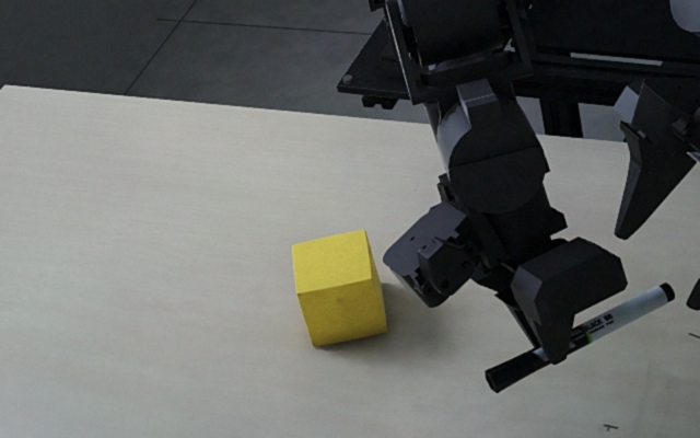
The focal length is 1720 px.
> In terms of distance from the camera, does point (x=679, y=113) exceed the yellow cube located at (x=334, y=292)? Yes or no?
No
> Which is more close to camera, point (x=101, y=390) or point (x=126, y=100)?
point (x=101, y=390)
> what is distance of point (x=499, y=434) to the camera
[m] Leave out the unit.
1.25
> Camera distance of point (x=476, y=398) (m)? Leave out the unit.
1.28
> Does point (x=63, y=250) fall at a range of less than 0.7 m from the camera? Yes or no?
No
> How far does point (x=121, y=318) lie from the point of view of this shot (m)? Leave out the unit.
1.43
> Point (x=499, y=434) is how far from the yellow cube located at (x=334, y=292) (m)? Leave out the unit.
0.17
